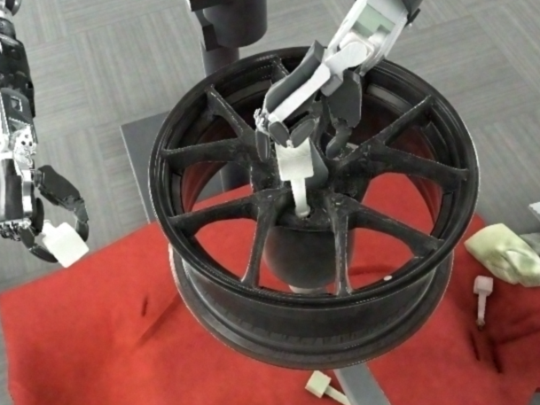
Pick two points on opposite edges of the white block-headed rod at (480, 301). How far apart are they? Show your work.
True span ≈ 14.0 cm
Opposite edges: (477, 325), (484, 276)
Span in the image = sqrt((484 - 477)^2 + (325 - 276)^2) = 49 px
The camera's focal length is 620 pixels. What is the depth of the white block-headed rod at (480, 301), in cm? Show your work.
Distance from the camera = focal length * true span / span in the image = 620 * 14.0 / 49 = 177.1 cm
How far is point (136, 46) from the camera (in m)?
2.432
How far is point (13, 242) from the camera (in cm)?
200.0
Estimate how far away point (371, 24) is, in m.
0.653
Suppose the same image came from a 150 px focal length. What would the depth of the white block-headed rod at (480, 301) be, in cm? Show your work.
Distance from the camera = focal length * true span / span in the image = 150 * 14.0 / 49 = 42.9 cm
